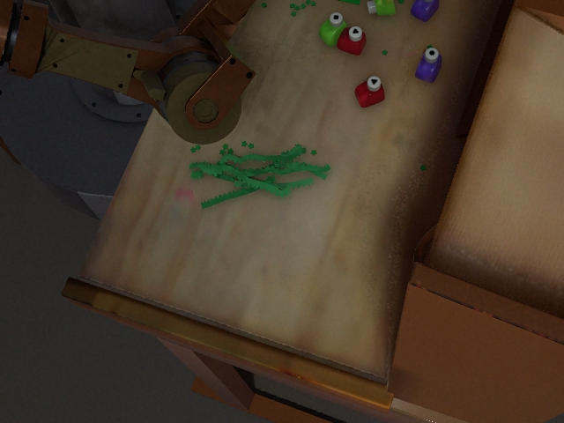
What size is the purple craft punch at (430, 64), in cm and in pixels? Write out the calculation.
True span ≈ 3.8 cm
Opposite edges: (423, 80), (437, 50)
Apparent span = √((437 − 423)² + (80 − 50)²) = 33 px
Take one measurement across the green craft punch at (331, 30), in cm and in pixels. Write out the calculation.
True span ≈ 3.7 cm
Opposite edges: (323, 41), (342, 18)
Apparent span = √((342 − 323)² + (41 − 18)²) = 30 px
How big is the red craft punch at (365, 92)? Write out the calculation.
True span ≈ 3.2 cm
Opposite edges: (356, 96), (382, 87)
Apparent span = √((382 − 356)² + (96 − 87)²) = 28 px
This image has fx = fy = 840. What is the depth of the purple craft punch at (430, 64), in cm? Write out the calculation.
Depth = focal length × true span / apparent span = 840 × 3.8 / 33 = 96.7 cm
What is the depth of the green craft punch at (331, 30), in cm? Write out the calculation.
Depth = focal length × true span / apparent span = 840 × 3.7 / 30 = 103.6 cm
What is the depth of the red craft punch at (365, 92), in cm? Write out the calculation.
Depth = focal length × true span / apparent span = 840 × 3.2 / 28 = 96.0 cm
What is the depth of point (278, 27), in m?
1.026
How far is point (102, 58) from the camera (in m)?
0.666
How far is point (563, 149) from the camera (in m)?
0.629
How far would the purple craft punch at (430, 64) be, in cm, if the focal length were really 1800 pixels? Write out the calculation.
Depth = focal length × true span / apparent span = 1800 × 3.8 / 33 = 207.3 cm
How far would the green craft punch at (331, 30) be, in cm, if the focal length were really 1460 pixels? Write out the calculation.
Depth = focal length × true span / apparent span = 1460 × 3.7 / 30 = 180.1 cm
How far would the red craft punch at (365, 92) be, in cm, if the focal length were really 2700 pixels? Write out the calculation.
Depth = focal length × true span / apparent span = 2700 × 3.2 / 28 = 308.6 cm
